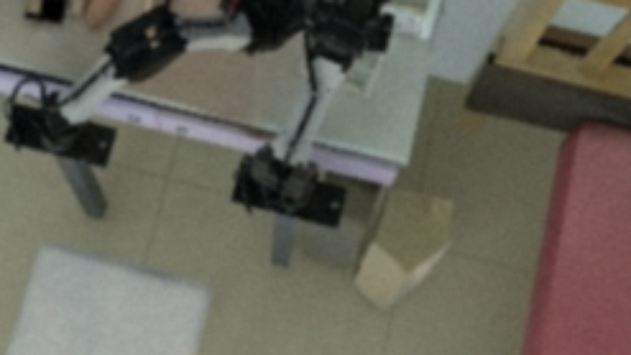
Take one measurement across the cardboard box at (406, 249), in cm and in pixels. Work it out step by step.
True size ≈ 14.7 cm
Opposite edges: (370, 233), (433, 262)
Size in the image = sqrt((433 - 370)^2 + (262 - 233)^2) = 69 px
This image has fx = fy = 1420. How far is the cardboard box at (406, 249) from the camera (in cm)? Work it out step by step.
Distance = focal length * true size / size in the image = 1420 * 14.7 / 69 = 302.5 cm
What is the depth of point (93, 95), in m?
2.57
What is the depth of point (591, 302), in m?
2.92
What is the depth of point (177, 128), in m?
2.87
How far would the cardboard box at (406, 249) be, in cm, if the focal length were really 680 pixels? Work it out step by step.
Distance = focal length * true size / size in the image = 680 * 14.7 / 69 = 144.9 cm
